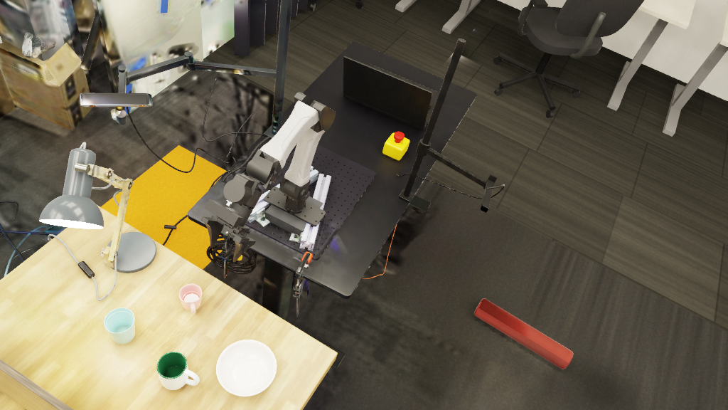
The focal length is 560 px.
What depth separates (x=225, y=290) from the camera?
1662 mm

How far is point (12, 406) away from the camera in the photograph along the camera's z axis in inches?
53.60

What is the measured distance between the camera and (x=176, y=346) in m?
1.528

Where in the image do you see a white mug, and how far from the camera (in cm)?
(176, 366), 148.4 cm

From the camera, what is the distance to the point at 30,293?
1.552 m

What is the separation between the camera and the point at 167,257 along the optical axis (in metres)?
1.700

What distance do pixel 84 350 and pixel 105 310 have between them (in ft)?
0.402

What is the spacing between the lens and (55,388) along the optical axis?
1405 mm

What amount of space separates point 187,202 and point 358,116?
1.032 m

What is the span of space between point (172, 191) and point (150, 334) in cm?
134.6

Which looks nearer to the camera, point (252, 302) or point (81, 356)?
point (81, 356)

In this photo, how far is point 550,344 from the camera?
247.2 centimetres

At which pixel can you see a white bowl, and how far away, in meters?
(247, 371), 1.512 meters

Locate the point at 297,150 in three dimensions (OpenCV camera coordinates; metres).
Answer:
(-0.196, -0.160, 1.644)

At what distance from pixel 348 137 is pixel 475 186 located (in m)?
1.220

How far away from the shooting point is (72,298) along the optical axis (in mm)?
1564

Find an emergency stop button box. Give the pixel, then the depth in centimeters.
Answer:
(397, 143), 210.0 centimeters

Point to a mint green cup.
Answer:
(121,327)

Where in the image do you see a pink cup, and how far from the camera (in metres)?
[189, 290], 1.600 metres

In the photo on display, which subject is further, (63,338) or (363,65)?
(363,65)

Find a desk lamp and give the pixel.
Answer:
(124,249)

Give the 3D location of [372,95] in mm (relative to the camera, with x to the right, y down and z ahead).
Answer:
(32, -435, 2210)
